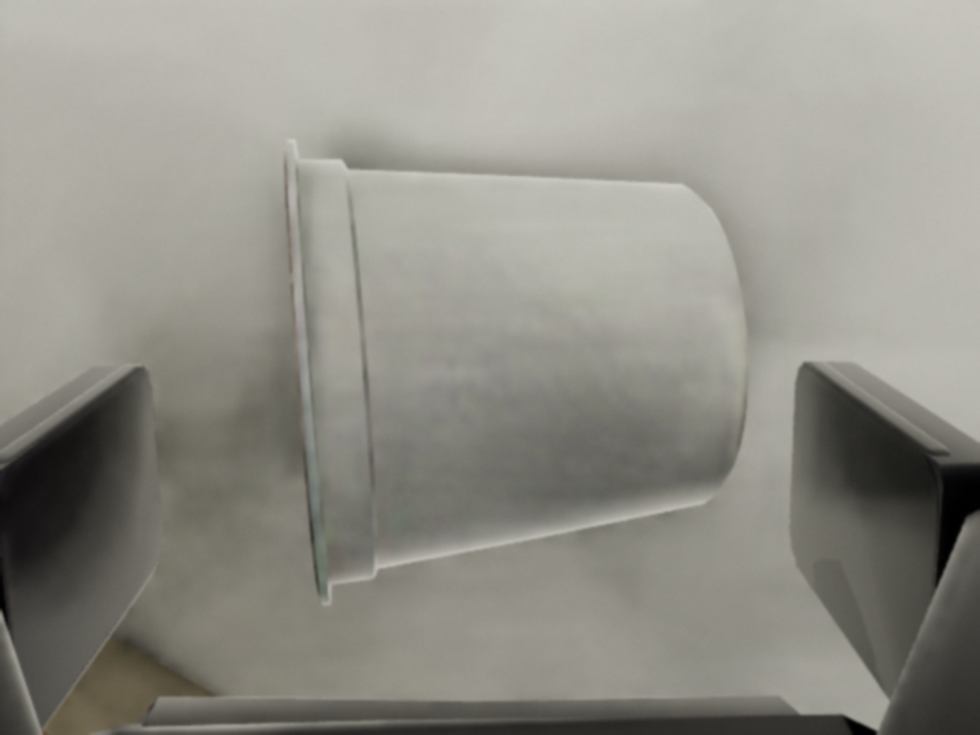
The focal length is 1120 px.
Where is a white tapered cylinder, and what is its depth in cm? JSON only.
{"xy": [587, 369], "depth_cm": 10.7}
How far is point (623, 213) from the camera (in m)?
0.12
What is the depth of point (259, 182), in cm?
14.1
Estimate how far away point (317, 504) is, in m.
0.10
